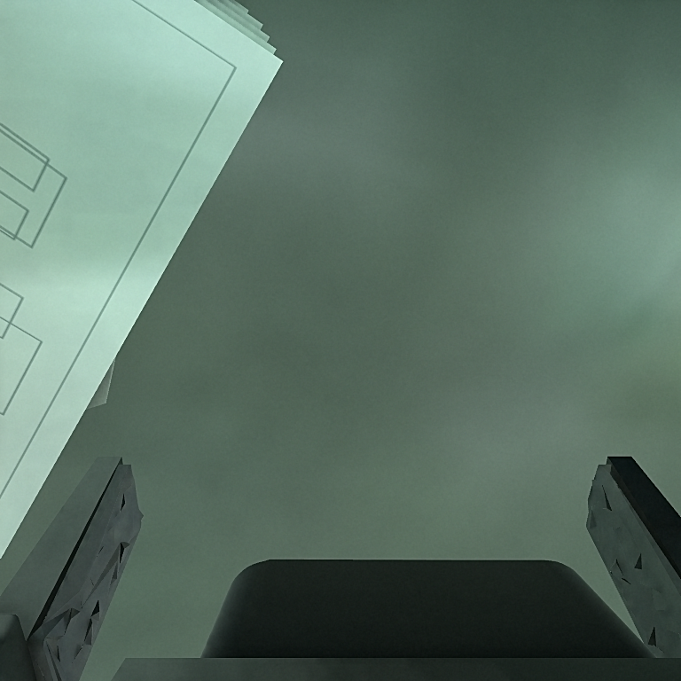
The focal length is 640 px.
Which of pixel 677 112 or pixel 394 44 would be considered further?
pixel 677 112

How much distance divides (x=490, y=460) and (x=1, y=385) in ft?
3.64

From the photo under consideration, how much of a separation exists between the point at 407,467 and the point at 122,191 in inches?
41.27

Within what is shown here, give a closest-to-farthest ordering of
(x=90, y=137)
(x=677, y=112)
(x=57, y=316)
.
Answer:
(x=90, y=137) < (x=57, y=316) < (x=677, y=112)

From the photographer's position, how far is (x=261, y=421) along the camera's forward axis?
1.09 metres

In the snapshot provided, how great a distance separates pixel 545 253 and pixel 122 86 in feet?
3.17

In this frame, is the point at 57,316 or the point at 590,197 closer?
the point at 57,316

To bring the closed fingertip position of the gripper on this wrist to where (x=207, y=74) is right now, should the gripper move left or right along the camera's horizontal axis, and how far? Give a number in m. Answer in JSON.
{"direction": "left", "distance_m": 0.046}

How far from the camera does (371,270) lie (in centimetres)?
101.3

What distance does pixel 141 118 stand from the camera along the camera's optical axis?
199 millimetres

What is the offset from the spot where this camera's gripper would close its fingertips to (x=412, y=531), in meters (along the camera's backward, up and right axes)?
(-1.147, -0.350, 0.139)

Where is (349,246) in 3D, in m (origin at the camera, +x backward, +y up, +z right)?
(-0.988, 0.146, 0.014)

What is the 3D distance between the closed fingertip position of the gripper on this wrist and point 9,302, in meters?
0.15

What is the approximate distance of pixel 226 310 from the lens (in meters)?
0.99

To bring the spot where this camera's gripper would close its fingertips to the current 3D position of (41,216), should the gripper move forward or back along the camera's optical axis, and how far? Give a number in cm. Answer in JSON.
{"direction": "forward", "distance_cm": 8.5}

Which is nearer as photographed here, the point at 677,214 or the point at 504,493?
the point at 677,214

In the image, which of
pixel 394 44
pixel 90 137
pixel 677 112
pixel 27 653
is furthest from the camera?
pixel 677 112

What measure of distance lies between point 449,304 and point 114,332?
0.89 metres

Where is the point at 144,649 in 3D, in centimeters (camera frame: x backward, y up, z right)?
(-124.4, -60.2, -38.3)

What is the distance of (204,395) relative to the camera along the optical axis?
104.2cm

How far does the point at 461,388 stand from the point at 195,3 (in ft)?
3.31

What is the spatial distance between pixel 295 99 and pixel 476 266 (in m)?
0.39

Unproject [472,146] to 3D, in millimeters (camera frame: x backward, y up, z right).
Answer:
(-964, 292, 199)

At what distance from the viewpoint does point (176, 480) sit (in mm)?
1098

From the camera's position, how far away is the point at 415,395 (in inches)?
44.54

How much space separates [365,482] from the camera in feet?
3.90

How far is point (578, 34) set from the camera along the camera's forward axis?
928mm
